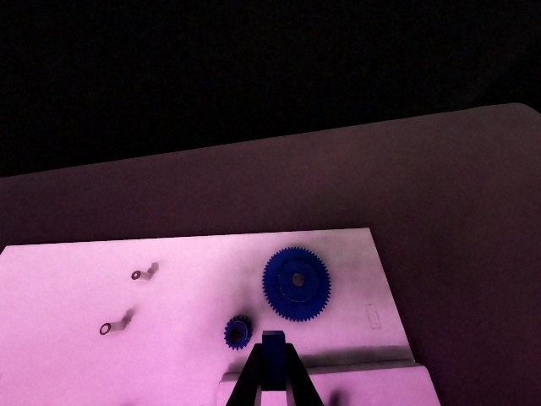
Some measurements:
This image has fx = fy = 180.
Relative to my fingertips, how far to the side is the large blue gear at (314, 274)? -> Right: 3.8 cm
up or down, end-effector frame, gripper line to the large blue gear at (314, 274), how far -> Up: 0.8 cm
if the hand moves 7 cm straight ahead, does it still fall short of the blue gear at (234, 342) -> No
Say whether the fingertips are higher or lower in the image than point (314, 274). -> Lower
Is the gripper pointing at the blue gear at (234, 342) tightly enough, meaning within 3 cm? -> No
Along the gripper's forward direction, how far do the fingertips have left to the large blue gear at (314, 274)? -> 5.8 cm
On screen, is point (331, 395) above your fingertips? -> No
